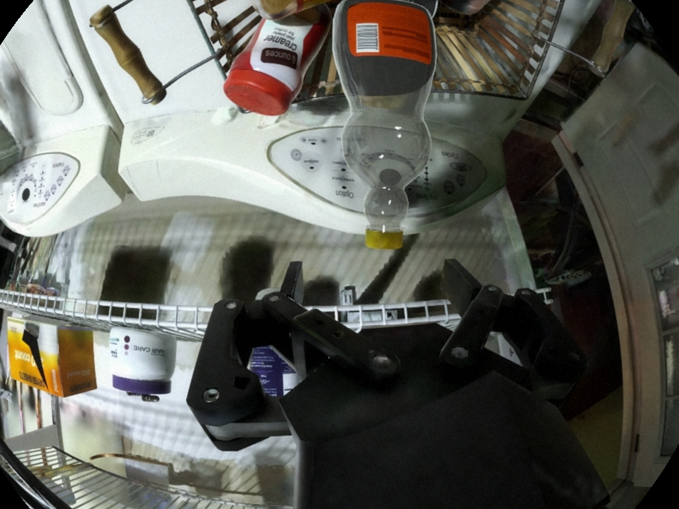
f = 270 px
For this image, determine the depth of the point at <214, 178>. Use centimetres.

37.9 centimetres

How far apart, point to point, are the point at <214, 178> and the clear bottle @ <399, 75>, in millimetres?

311 millimetres

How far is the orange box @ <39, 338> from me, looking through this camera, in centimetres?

23.4 centimetres

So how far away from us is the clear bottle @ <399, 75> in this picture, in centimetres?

19.0 centimetres

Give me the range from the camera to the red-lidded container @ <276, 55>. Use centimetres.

17.6 centimetres

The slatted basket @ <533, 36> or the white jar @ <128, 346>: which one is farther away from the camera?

the white jar

